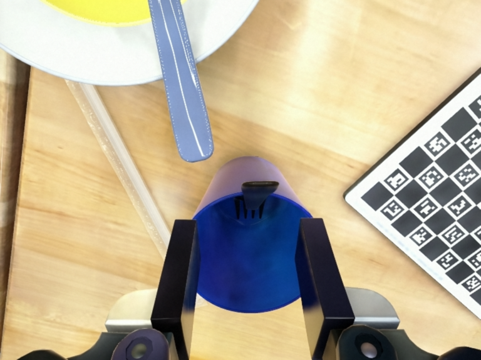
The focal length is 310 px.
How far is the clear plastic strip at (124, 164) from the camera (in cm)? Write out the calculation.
True size ≈ 1.8 cm
Endpoints: (114, 170), (133, 159)
Size in pixels = sqrt((133 - 114)^2 + (170 - 159)^2) = 22 px
Distance = focal length * true size / size in pixels = 310 * 1.8 / 22 = 25.4 cm
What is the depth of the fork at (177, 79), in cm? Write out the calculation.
True size ≈ 1.7 cm
Endpoints: (164, 82), (198, 75)
Size in pixels = sqrt((198 - 164)^2 + (82 - 75)^2) = 35 px
Distance = focal length * true size / size in pixels = 310 * 1.7 / 35 = 15.1 cm
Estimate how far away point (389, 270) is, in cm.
29.7
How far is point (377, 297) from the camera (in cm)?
8.0
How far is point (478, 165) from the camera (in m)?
0.249
